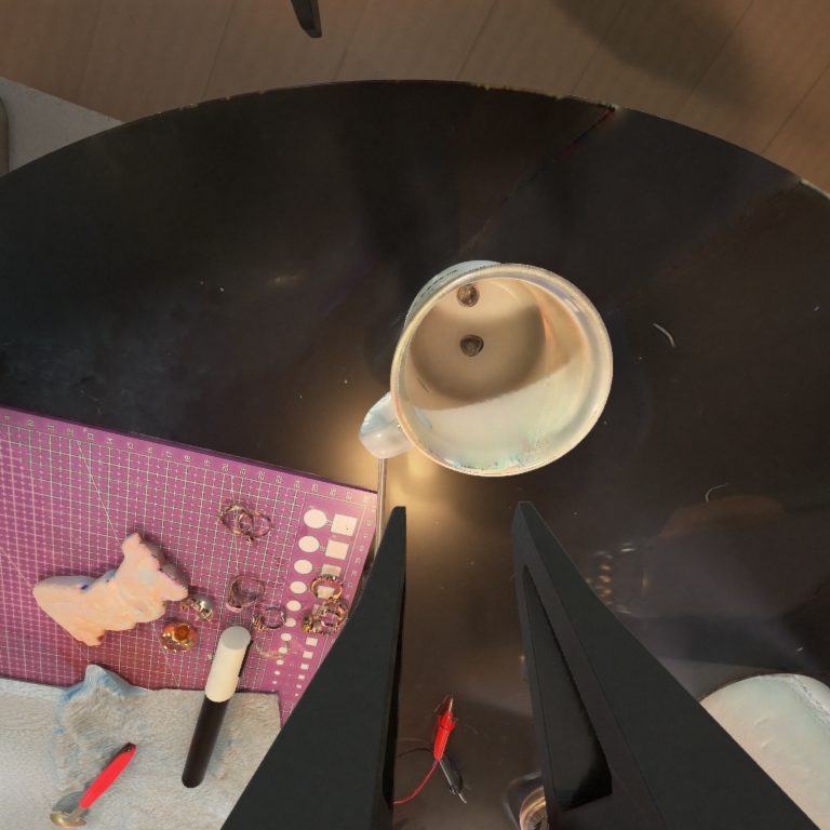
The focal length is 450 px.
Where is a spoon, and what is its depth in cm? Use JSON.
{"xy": [110, 768], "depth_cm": 32.8}
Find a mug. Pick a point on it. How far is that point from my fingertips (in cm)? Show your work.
Where the fingertips would meet: pixel (459, 516), depth ≈ 12.2 cm
Mug: pixel (519, 371), depth ≈ 22.6 cm
Forward = object depth - fingertip depth = 22.6 - 12.2 = 10.4 cm
Right of the fingertips ≈ 4.1 cm
Down from the fingertips ≈ -5.0 cm
Total distance = √(forward² + right² + down²) = √(10.4² + 4.1² + (-5.0)²) = 12.2 cm
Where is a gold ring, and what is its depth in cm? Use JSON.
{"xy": [181, 637], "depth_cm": 28.2}
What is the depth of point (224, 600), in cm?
28.4
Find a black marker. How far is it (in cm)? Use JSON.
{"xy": [191, 778], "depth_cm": 31.6}
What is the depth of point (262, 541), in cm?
26.6
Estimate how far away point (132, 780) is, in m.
0.348
